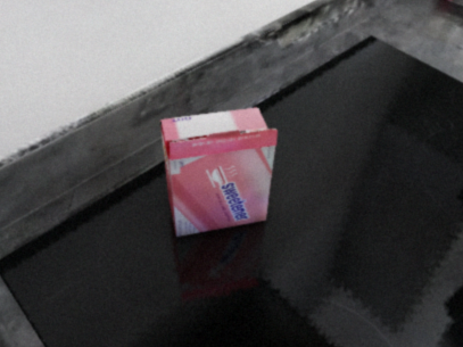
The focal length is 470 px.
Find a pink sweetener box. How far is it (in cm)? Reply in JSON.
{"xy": [223, 181], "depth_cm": 56.6}
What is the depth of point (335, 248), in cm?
61.8
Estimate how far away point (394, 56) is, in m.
0.944
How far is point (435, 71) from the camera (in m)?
0.913
